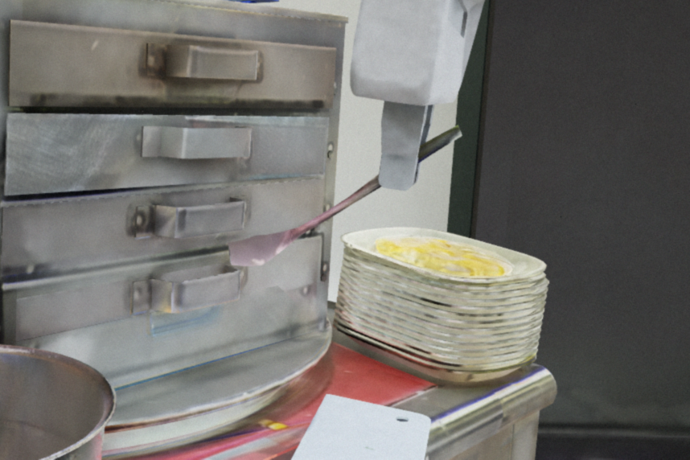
(1) How wide do my fingers need to spread to hold the steel steamer drawer at (43, 73)? (in m)
Solution: 0.052 metres
(2) How much jaw opening does the grey steel steamer drawer at (293, 149) require? (in m)
Solution: 0.051 metres
(3) The steel steamer drawer at (43, 73) is how far from the camera? (in m)
Solution: 0.565 metres
(4) depth from camera for the grey steel steamer drawer at (293, 149)
(in m)
Solution: 0.758 metres
